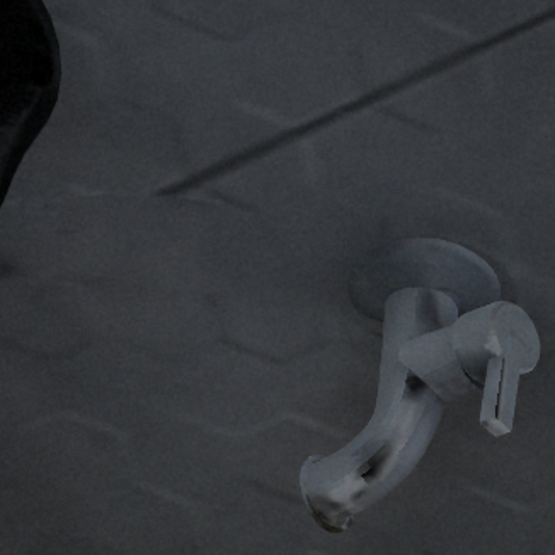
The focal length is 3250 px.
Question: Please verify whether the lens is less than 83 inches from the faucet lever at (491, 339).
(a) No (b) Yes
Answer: b

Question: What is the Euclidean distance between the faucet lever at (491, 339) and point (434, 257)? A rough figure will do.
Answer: 2 inches.

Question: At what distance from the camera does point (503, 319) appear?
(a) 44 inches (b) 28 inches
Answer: a

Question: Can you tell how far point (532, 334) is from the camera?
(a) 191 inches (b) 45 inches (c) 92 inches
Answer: b

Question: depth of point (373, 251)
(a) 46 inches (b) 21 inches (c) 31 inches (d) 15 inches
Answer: a

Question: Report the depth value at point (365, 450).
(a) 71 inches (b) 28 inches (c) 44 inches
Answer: c

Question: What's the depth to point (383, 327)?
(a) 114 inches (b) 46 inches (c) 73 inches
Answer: b

